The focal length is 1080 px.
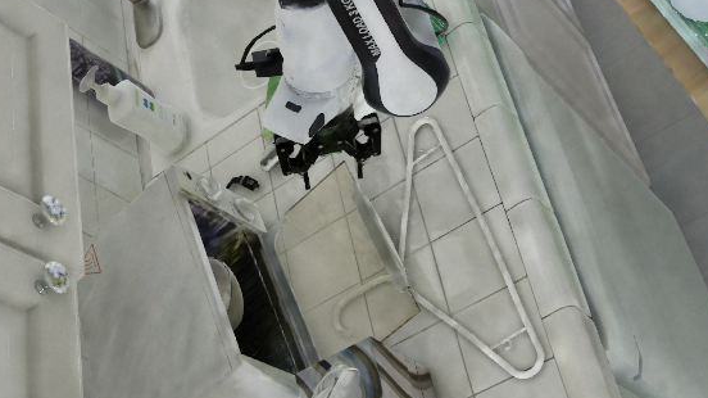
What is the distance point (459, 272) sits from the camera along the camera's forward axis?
1379 millimetres

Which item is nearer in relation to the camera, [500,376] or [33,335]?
[33,335]

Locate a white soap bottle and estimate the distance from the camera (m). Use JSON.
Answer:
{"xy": [127, 105], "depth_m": 1.717}

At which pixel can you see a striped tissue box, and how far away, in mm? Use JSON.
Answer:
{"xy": [394, 378], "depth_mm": 1255}

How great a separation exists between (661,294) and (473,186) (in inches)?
17.62

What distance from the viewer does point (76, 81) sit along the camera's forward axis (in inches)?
71.87

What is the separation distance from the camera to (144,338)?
1373mm

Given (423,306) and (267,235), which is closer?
(423,306)

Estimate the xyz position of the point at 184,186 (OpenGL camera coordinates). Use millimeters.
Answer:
(-229, 16, -1455)

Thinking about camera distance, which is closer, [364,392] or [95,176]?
[364,392]

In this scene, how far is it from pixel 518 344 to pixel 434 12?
404 millimetres

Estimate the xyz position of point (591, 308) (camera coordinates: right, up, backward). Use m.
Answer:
(0.289, -0.133, -1.325)

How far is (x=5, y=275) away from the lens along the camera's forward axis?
0.958 meters

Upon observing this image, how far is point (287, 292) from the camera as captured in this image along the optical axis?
149.1 cm

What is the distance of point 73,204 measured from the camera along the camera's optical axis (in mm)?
1091

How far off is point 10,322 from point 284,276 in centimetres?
60.5

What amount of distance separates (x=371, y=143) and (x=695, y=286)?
807 mm

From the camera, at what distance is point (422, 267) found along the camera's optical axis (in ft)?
4.650

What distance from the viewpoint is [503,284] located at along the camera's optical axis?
1.334 metres
